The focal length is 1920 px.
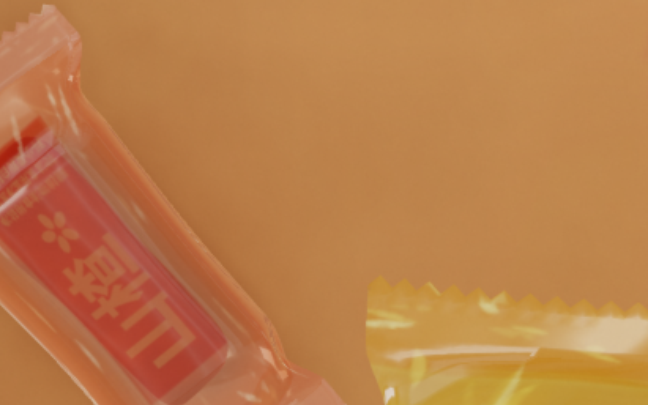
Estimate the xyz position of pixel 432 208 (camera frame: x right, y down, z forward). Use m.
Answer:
(0.017, 0.001, 0.306)

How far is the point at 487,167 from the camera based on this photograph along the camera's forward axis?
30.5 centimetres

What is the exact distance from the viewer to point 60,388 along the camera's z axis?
313 millimetres

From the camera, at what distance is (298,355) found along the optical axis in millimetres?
310

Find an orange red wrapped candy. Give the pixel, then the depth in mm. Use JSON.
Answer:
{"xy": [223, 378], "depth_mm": 288}

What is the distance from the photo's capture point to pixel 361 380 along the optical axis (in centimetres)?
31.1

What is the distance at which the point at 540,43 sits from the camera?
301 mm

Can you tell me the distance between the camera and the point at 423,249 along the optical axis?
307mm

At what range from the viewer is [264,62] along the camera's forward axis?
11.96 inches

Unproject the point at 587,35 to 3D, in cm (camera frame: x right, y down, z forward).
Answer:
(4.1, -2.6, 30.1)

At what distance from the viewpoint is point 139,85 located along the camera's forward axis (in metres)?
0.30
